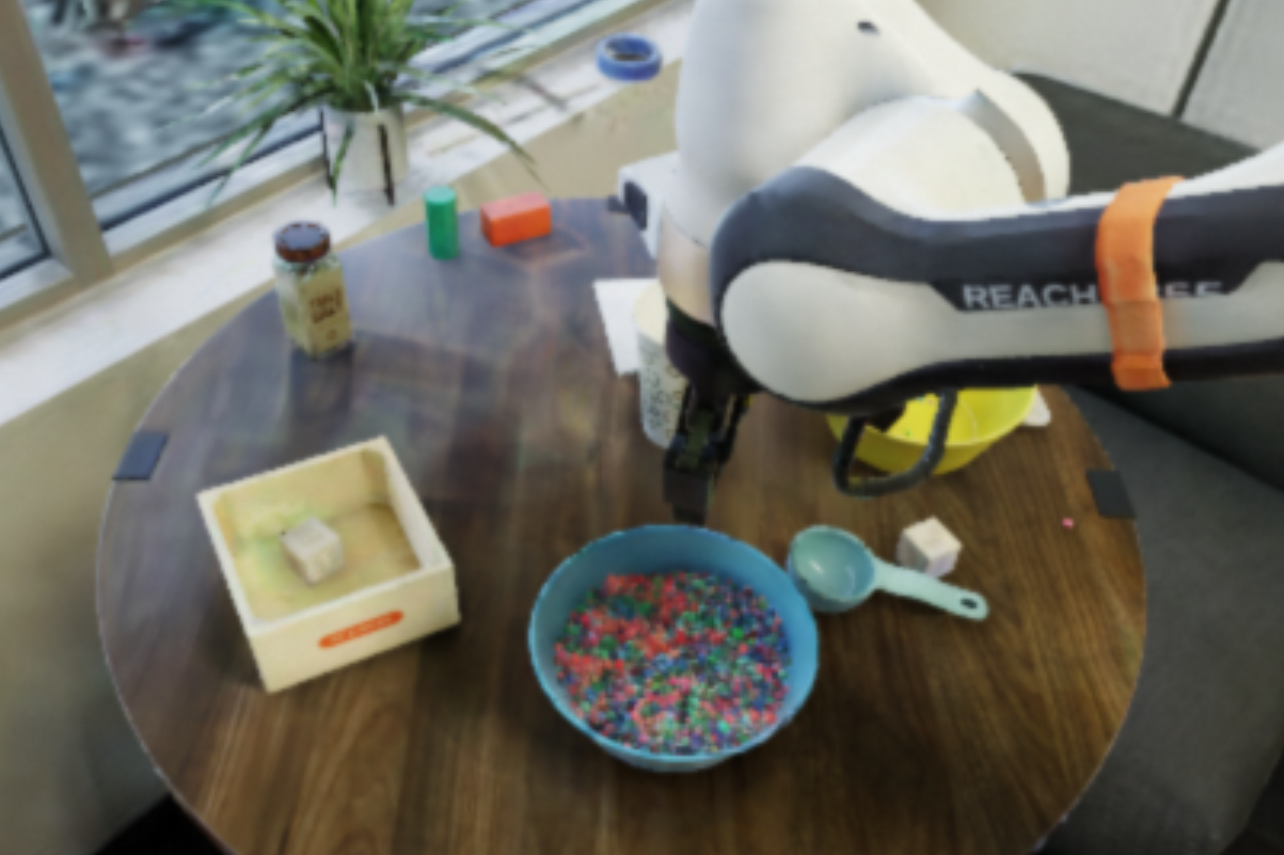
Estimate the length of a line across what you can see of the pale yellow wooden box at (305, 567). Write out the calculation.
Real size ≈ 13.0 cm
Edge pixels: (231, 594), (428, 523)
Size in pixels = √((428 - 231)² + (594 - 523)²) = 209 px
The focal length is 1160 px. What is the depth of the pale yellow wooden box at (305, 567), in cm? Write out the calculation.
Distance = focal length × real size / size in pixels = 1160 × 13.0 / 209 = 72.2 cm
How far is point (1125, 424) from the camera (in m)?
1.929
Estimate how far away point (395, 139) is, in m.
1.430
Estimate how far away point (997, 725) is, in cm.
74.6
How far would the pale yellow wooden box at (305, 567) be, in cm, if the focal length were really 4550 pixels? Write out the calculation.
Distance = focal length × real size / size in pixels = 4550 × 13.0 / 209 = 283.0 cm
